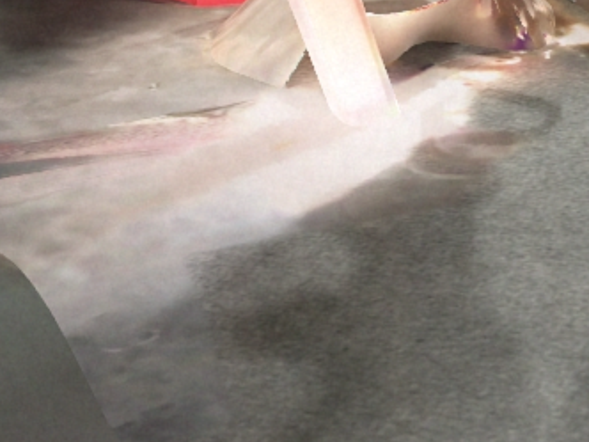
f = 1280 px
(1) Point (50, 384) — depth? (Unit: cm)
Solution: 56.9 centimetres
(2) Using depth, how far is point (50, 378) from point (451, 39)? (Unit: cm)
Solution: 71.6 centimetres
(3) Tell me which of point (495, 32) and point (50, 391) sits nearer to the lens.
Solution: Point (50, 391)
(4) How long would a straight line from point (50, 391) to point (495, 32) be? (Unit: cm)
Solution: 71.4 centimetres
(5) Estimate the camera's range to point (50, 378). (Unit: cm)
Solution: 57.2 centimetres
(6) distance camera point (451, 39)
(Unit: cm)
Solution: 119.7 centimetres
